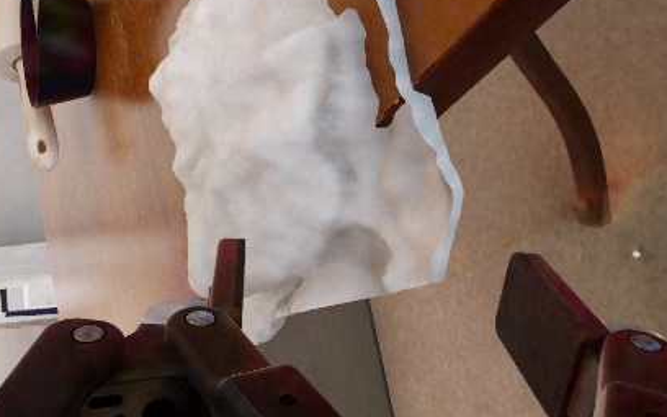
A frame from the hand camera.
* **est. distance the white crumpled paper towel @ (288, 76) to the black measuring cup @ (74, 58):** 29 centimetres
* **sensor-to-black measuring cup @ (74, 58) distance:** 43 centimetres
* **pixel (496, 120) minus pixel (259, 97) depth:** 103 centimetres
* **more distant: pixel (564, 404) or pixel (275, 94):** pixel (275, 94)
* **the white crumpled paper towel @ (288, 76) depth:** 19 centimetres
* **pixel (581, 8) distance from viewpoint:** 106 centimetres
